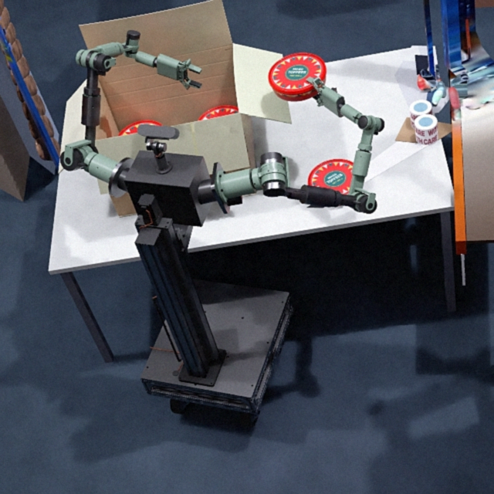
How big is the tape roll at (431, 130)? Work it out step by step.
True size ≈ 10.0 cm
Edges: (414, 125), (437, 125)
Size in the image = 437 - 414 = 23 px
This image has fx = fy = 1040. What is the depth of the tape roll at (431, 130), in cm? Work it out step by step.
Depth = focal length * true size / size in the image = 1040 * 10.0 / 23 = 452.2 cm
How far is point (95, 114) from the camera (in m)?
4.123
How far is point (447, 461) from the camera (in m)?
4.460
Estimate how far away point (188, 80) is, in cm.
433.8
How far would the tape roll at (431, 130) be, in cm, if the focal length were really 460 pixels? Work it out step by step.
Depth = focal length * true size / size in the image = 460 * 10.0 / 23 = 200.0 cm
